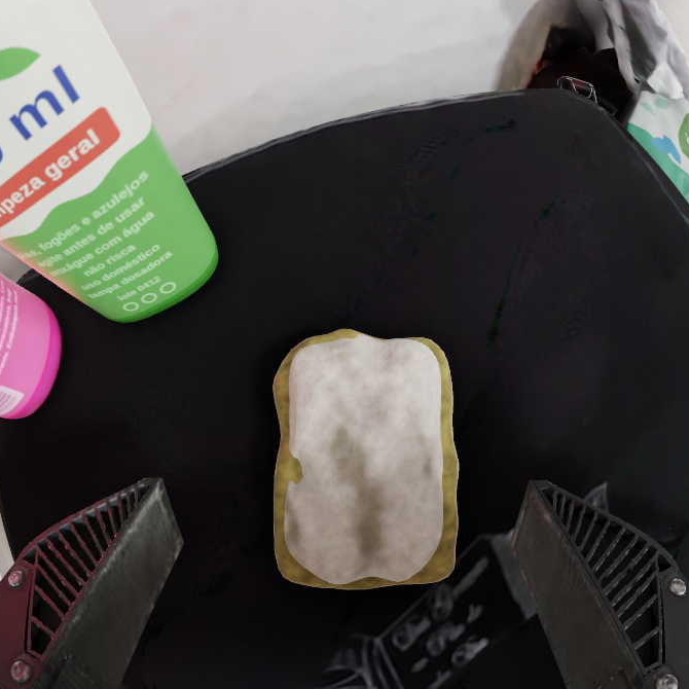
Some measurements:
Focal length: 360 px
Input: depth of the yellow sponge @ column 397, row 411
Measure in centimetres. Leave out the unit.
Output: 11.5
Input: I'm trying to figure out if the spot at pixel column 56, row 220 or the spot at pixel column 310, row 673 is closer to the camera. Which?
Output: spot at pixel column 56, row 220
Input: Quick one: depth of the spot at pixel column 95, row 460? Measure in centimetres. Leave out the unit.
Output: 13.7
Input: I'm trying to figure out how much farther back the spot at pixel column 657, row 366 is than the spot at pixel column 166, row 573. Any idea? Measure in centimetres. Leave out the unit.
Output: 6.4
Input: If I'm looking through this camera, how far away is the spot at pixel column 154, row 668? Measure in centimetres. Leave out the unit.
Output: 10.4
